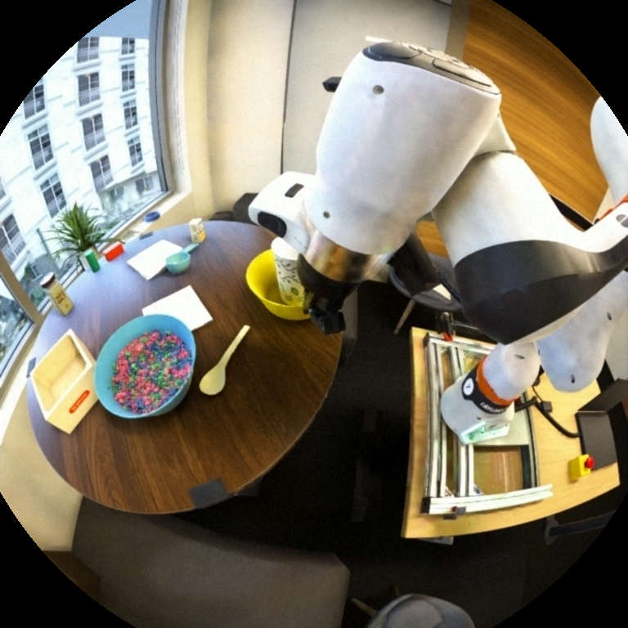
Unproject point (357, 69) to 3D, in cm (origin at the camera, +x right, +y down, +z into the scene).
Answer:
(2.0, -11.1, 7.3)

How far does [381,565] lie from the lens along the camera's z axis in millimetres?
757

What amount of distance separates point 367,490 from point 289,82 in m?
2.354

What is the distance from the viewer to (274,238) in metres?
0.638

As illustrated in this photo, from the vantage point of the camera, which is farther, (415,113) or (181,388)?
(181,388)

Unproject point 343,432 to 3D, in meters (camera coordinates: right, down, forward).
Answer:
(0.168, 0.665, 1.285)

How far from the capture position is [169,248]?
1.836 feet

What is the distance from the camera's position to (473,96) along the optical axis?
2.28 inches

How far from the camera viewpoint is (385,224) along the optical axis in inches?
5.51

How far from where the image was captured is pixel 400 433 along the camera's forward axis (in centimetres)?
128.9

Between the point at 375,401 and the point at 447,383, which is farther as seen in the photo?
the point at 375,401

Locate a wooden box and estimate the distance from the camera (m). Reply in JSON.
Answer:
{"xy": [63, 410], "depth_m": 0.223}

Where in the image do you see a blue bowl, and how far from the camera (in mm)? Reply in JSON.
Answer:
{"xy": [132, 329], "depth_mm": 332}

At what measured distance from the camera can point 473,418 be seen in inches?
16.58

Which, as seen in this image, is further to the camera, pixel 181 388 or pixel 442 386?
pixel 442 386

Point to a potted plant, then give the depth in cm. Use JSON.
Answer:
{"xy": [83, 231], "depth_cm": 66.1}

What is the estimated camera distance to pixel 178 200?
4.342 ft

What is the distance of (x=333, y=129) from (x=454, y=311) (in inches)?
58.59

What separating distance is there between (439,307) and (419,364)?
33.82 inches

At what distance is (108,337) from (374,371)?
148.1 cm
